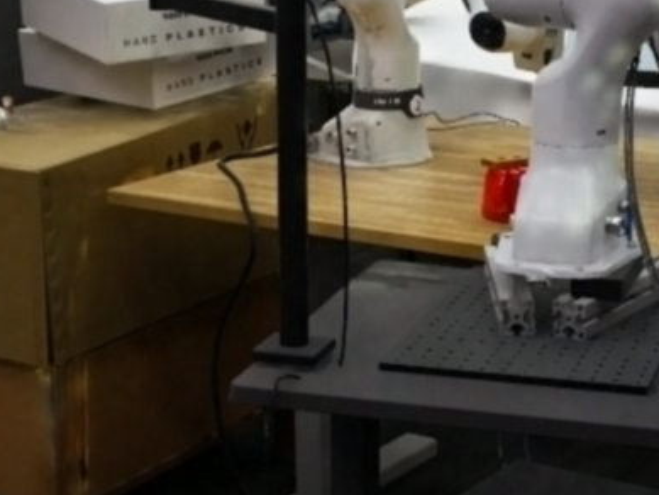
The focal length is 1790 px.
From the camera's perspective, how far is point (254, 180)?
3160mm

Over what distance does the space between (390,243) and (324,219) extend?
0.14m

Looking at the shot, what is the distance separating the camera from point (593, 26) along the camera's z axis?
2167mm

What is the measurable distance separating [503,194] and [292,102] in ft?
2.73

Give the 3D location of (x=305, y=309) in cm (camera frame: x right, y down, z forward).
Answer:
(-2.8, 7.3, 210.6)

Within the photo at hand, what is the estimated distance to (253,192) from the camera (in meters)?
3.06

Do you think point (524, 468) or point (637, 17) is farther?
point (524, 468)

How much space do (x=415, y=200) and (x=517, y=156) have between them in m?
0.22

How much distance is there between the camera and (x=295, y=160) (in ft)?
6.75

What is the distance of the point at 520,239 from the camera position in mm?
2193

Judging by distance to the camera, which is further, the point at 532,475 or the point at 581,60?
the point at 532,475

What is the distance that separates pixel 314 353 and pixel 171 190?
3.464ft

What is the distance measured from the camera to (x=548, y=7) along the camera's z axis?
219.7 centimetres

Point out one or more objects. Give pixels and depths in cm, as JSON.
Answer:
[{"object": "black cable", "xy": [222, 438], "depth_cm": 301.8}]

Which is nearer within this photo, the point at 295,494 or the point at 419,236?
the point at 419,236

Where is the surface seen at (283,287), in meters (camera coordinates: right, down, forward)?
(-0.054, 0.047, 2.096)

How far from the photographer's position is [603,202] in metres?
2.21

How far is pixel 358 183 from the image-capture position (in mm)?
3121
